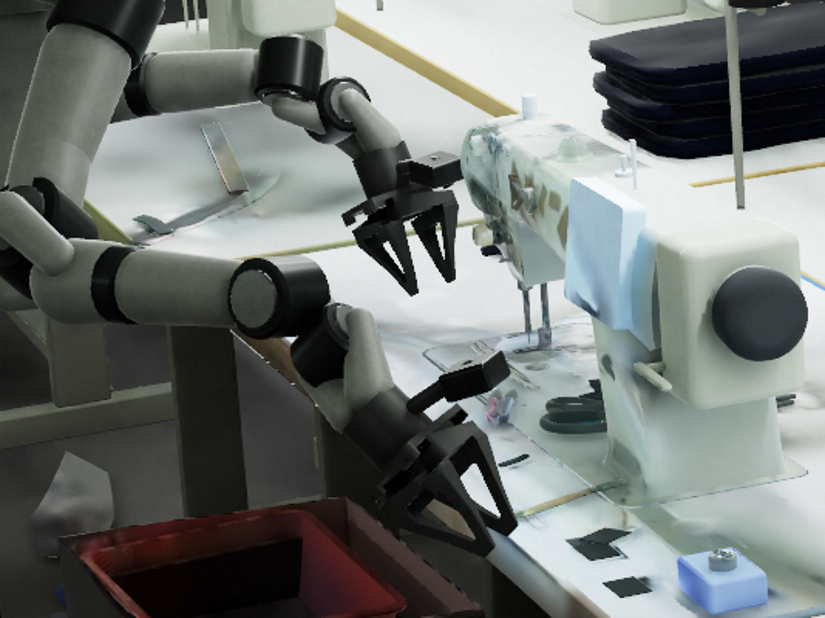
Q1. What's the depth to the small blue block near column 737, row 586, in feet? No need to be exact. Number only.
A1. 10

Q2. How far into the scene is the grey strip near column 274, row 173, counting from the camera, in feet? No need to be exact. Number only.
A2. 14

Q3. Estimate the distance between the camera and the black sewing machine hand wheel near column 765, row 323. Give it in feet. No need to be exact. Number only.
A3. 10

